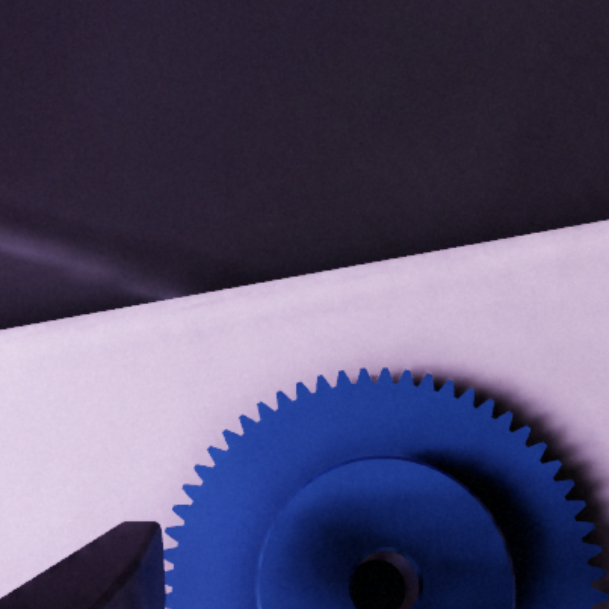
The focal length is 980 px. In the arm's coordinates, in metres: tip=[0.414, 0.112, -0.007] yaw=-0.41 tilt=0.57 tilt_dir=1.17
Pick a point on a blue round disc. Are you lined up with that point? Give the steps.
Blue round disc: at (499, 502)
Going straight down, the gripper lands at: (375, 578)
Offset right in the image: about 0.018 m
Offset up in the image: about 0.010 m
Image right, in the arm's axes = (cos(yaw), sin(yaw)) = (cos(-0.41), sin(-0.41)) = (0.917, -0.399)
Image up, in the arm's axes = (-sin(yaw), cos(yaw)) = (0.399, 0.917)
Move = offset right * image right + offset up * image up = 0.018 * (0.917, -0.399) + 0.010 * (0.399, 0.917) = (0.020, 0.002) m
Target = tip + move = (0.414, 0.112) + (0.020, 0.002) = (0.434, 0.114) m
Length of the move = sqrt(0.020^2 + 0.002^2) = 0.02010 m
Lined up (within 0.02 m)? 0.02010 >= 0.02, so no
